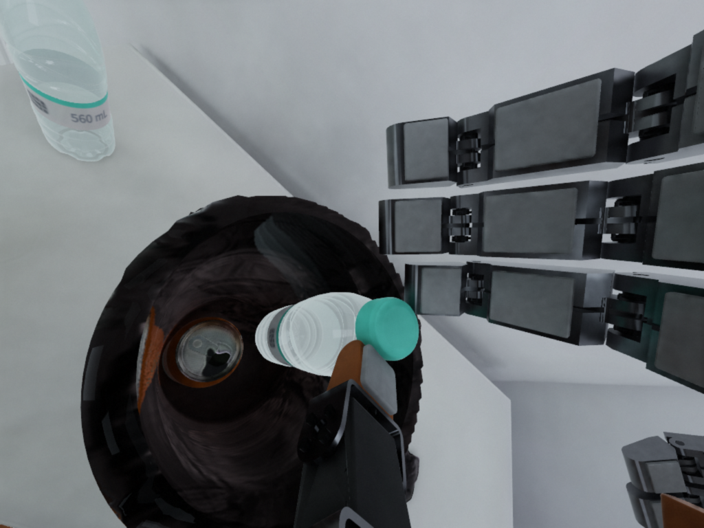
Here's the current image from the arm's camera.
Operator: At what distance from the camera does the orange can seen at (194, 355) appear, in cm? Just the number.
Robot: 22.7
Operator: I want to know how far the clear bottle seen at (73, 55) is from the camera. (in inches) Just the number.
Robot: 8.4
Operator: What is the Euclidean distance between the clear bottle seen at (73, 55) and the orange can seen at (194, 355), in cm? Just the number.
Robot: 27.8
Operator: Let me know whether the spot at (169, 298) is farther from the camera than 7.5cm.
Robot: yes
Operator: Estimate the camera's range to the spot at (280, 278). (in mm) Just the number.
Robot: 283
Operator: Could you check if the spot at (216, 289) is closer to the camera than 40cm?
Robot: yes
